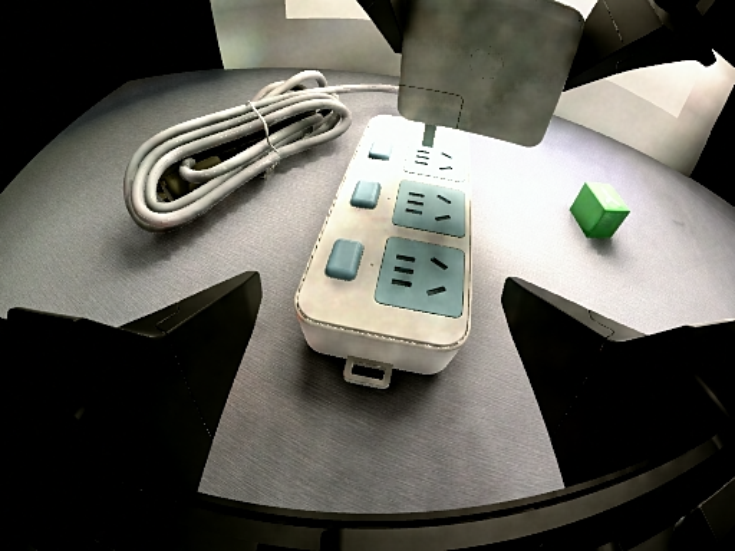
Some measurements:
In the plane perpendicular to the gripper's axis, the tool must move to align with the coiled power strip cable at pixel (x=270, y=132) by 7.9 centimeters to the left and 5.1 centimeters up.
In its own frame, the gripper should go toward the white power strip at pixel (x=408, y=228) by 1.3 centimeters to the right and 0.7 centimeters up.
Expressed in the hand's own frame, the displacement to the green cube at pixel (x=597, y=208) is 14.9 centimeters to the right, 1.5 centimeters up and 8.1 centimeters forward.
For the tool tip to get to the grey power strip cable at pixel (x=352, y=89), move it 1.9 centimeters to the left, 8.6 centimeters up and 19.6 centimeters forward.
Pointing the TCP at the white plug adapter at pixel (x=477, y=65) means moving it in the image up.
From the wrist cam's viewpoint, getting the tool on point (x=148, y=106) means going up.
